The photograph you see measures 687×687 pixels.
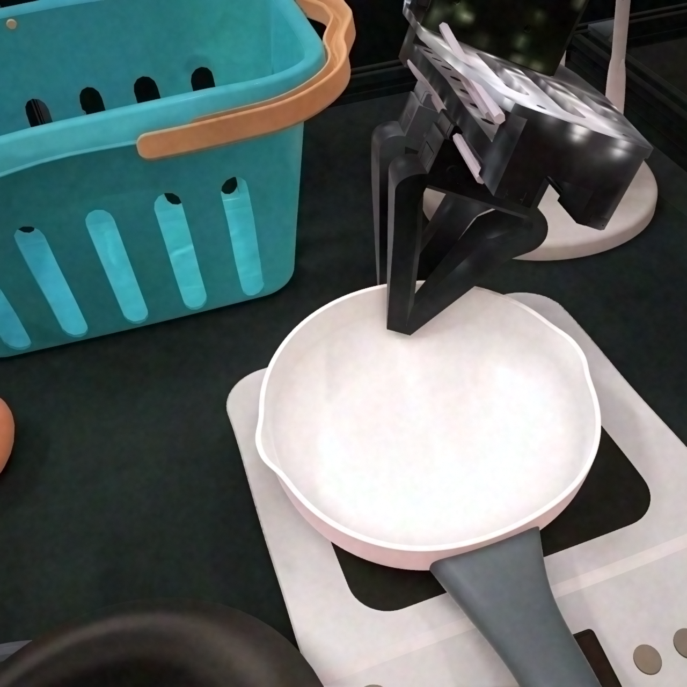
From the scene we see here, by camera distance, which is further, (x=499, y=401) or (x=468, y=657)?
(x=499, y=401)

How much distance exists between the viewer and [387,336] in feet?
1.032

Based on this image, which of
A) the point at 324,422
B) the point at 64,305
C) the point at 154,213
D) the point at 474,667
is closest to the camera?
the point at 474,667

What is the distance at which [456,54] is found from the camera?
221mm

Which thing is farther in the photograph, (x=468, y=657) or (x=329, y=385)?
(x=329, y=385)

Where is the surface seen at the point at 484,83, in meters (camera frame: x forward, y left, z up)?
(0.203, -0.037, 0.067)

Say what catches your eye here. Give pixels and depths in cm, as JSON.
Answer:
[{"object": "white frying pan", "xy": [450, 444], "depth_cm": 28.7}]

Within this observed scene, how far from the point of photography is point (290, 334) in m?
0.289

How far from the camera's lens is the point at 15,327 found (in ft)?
1.428

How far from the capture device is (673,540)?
0.851 ft

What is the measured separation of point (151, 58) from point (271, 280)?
0.522 ft

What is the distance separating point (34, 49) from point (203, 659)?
14.91 inches

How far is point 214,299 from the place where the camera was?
0.421 metres

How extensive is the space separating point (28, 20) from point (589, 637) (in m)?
0.427

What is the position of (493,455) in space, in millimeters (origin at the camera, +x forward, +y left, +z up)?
(282, -54, -41)

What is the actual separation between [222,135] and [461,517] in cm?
18.3

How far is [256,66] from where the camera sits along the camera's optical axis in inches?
18.24

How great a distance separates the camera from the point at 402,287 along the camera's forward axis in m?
0.287
